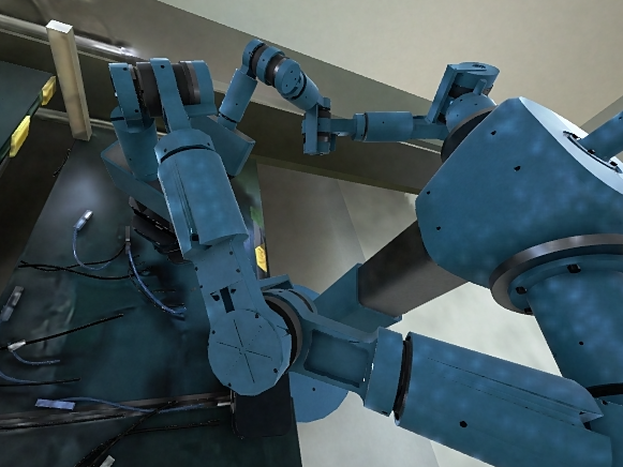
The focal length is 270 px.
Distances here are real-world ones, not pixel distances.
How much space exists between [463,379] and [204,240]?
23.8 centimetres

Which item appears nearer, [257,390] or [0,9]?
[257,390]

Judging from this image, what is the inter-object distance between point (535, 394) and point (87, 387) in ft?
2.032

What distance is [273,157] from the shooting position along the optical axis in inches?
43.46

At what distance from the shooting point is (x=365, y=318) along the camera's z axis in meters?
0.791

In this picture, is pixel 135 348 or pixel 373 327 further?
pixel 373 327

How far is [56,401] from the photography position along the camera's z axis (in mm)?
403

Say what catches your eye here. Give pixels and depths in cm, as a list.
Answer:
- blue cable (65,404): 40.7 cm
- black box (146,231): 55.7 cm

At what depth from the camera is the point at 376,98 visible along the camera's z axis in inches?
76.65

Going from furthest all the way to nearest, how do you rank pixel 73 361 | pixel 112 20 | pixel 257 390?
1. pixel 112 20
2. pixel 73 361
3. pixel 257 390

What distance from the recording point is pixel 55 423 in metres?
0.393

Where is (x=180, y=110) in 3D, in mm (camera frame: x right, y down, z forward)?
(-142, -130, 269)

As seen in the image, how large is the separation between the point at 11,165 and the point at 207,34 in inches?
50.98

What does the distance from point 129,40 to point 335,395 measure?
1.755 metres

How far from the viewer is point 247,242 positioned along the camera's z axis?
0.772 metres

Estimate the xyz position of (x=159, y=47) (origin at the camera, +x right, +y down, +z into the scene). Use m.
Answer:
(-0.716, -0.860, 1.147)

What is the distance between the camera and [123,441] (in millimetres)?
430

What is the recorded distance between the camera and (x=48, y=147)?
4.636ft
